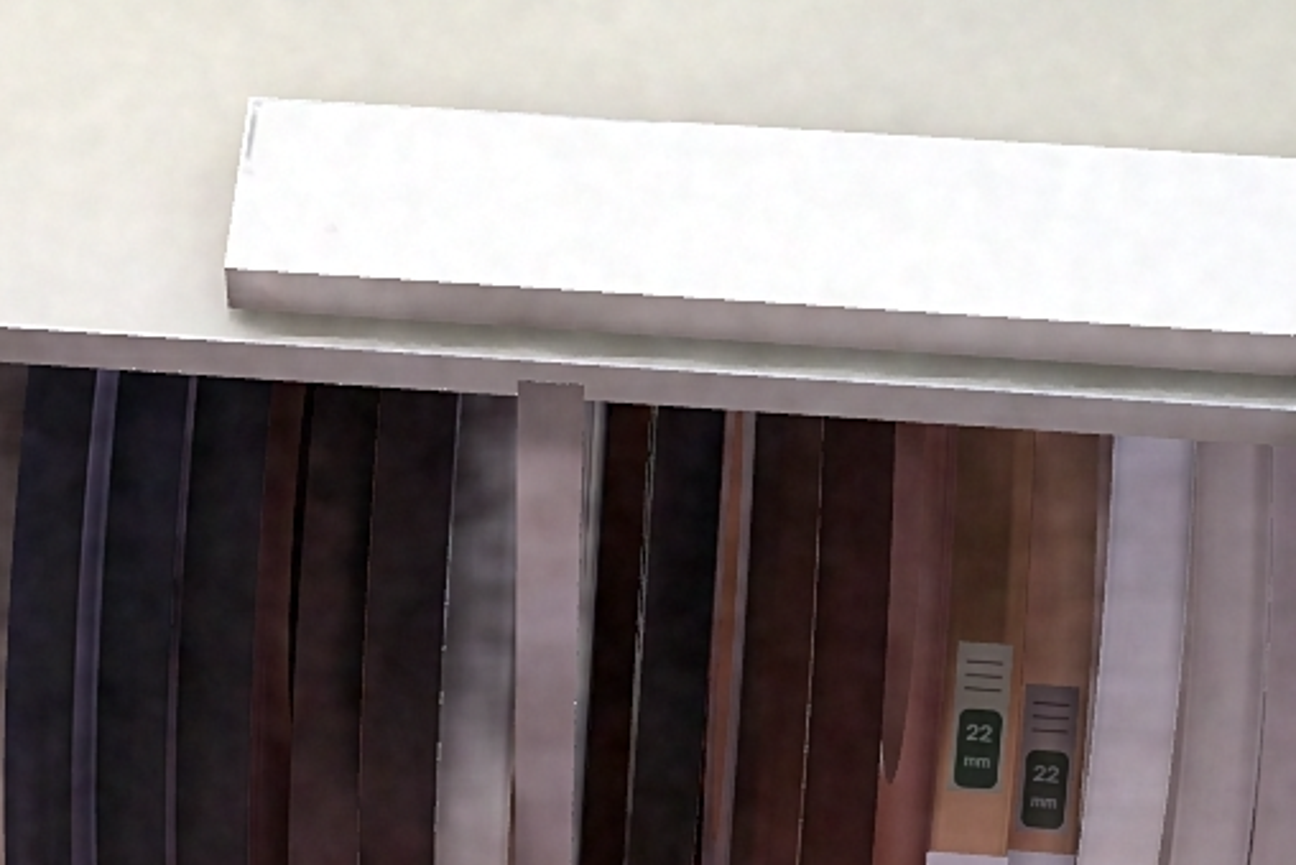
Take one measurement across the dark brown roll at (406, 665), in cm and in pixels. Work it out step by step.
Actual span ~ 2.4 cm
Opposite edges: (363, 663), (443, 667)
Span in pixels = sqrt((443 - 363)**2 + (667 - 663)**2) = 80 px
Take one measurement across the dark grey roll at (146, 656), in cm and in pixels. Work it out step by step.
Actual span ~ 2.4 cm
Opposite edges: (99, 655), (178, 657)
Span in pixels = sqrt((178 - 99)**2 + (657 - 655)**2) = 79 px
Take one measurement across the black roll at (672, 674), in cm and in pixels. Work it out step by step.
Actual span ~ 2.3 cm
Opposite edges: (635, 672), (708, 676)
Span in pixels = sqrt((708 - 635)**2 + (676 - 672)**2) = 73 px
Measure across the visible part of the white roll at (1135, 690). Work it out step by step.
Actual span ~ 2.5 cm
Opposite edges: (1089, 687), (1178, 693)
Span in pixels = sqrt((1178 - 1089)**2 + (693 - 687)**2) = 89 px
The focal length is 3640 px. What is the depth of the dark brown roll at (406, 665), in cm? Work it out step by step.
Depth = focal length * actual span / span in pixels = 3640 * 2.4 / 80 = 109.2 cm
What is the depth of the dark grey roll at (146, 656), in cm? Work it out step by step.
Depth = focal length * actual span / span in pixels = 3640 * 2.4 / 79 = 110.6 cm
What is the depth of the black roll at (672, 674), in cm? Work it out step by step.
Depth = focal length * actual span / span in pixels = 3640 * 2.3 / 73 = 114.7 cm
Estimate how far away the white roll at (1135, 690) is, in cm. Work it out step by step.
Depth = focal length * actual span / span in pixels = 3640 * 2.5 / 89 = 102.2 cm
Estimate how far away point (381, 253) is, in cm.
95.2
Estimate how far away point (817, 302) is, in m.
0.94
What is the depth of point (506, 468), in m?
1.12
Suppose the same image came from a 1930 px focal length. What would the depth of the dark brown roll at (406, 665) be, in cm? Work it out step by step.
Depth = focal length * actual span / span in pixels = 1930 * 2.4 / 80 = 57.9 cm
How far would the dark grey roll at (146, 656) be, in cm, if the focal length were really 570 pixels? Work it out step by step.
Depth = focal length * actual span / span in pixels = 570 * 2.4 / 79 = 17.3 cm
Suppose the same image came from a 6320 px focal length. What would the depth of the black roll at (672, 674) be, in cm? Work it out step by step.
Depth = focal length * actual span / span in pixels = 6320 * 2.3 / 73 = 199.1 cm
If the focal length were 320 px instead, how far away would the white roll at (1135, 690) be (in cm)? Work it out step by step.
Depth = focal length * actual span / span in pixels = 320 * 2.5 / 89 = 9.0 cm
